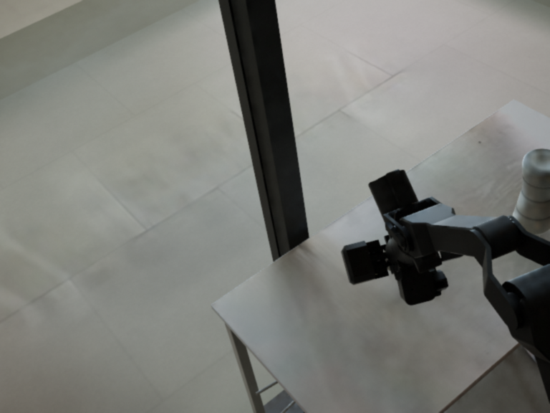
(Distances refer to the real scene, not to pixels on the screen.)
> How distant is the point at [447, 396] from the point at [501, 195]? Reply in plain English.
Looks like 43.9 centimetres.
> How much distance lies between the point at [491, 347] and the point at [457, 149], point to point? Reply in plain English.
Close to 46.7 centimetres.
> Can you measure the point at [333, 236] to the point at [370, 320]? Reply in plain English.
About 19.7 centimetres, straight-line.
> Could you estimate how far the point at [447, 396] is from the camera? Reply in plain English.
Somewhere near 103.0 centimetres.
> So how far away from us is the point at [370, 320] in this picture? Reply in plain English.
Estimated at 114.1 centimetres.
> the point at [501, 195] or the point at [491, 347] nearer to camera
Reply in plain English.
The closer one is the point at [491, 347].
